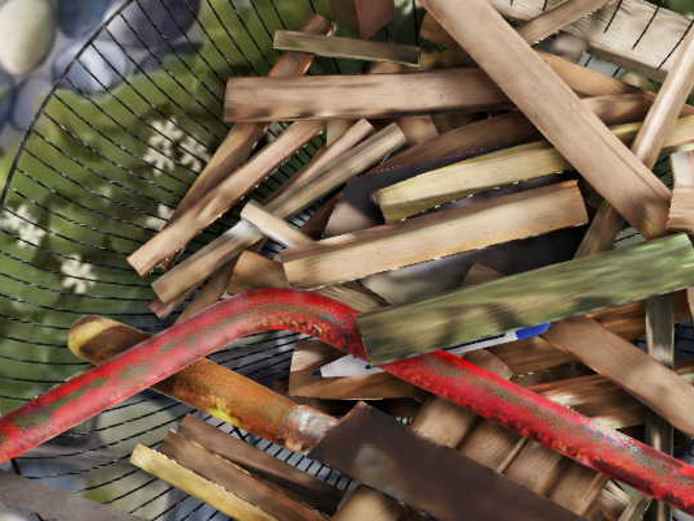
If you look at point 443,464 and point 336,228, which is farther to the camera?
point 336,228

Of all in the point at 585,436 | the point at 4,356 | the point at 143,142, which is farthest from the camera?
the point at 143,142

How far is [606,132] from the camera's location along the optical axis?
3.752 feet

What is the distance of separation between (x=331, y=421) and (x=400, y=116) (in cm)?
20.1

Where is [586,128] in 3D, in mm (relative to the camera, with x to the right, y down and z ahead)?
(135, -75, 1143)

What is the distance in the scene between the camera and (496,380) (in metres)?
1.080

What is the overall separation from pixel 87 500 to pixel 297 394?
13.4 centimetres

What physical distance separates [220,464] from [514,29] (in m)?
0.316

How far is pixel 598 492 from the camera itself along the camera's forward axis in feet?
3.528

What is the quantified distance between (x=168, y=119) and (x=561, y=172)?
0.239 meters

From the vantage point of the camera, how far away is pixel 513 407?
3.516ft

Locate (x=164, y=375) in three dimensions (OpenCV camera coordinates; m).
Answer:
(-0.099, 0.062, 1.099)

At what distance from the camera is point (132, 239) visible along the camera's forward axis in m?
1.195

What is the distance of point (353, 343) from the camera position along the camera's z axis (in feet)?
3.600

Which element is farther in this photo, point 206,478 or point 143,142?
point 143,142

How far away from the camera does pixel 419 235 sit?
3.716ft

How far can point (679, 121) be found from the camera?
1.156 m
